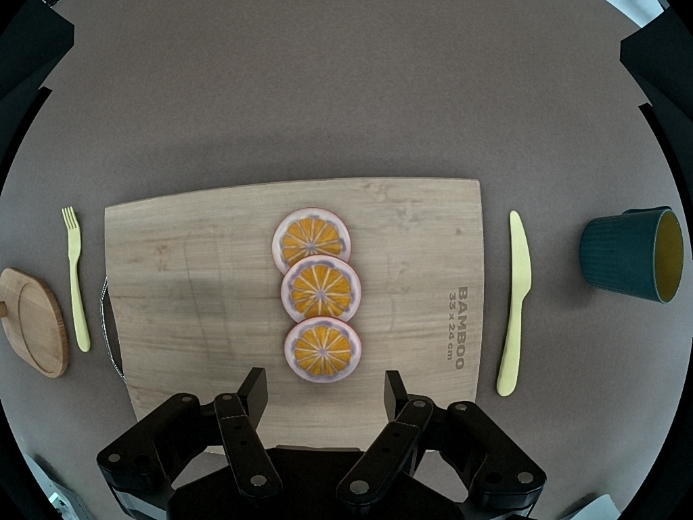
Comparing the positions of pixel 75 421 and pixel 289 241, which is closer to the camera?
pixel 289 241

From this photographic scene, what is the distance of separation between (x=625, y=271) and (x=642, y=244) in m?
0.030

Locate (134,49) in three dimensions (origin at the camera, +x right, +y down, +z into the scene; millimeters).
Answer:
(-248, -246, 200)

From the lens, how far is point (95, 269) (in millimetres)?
212

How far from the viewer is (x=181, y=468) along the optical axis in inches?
3.15

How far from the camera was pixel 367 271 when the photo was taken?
201 mm

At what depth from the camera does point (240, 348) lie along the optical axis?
7.91 inches

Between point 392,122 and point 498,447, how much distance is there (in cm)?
22.7

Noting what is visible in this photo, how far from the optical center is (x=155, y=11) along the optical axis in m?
0.197

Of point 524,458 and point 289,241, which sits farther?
point 289,241

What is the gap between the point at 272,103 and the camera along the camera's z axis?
0.210 metres

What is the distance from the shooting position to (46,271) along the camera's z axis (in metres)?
0.209

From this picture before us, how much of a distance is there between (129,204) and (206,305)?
0.115 metres

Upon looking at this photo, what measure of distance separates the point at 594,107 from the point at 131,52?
55.9 cm

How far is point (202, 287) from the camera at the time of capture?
0.198 metres

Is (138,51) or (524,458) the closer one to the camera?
(524,458)

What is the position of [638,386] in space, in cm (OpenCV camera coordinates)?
(45.6, 19.8, 24.0)
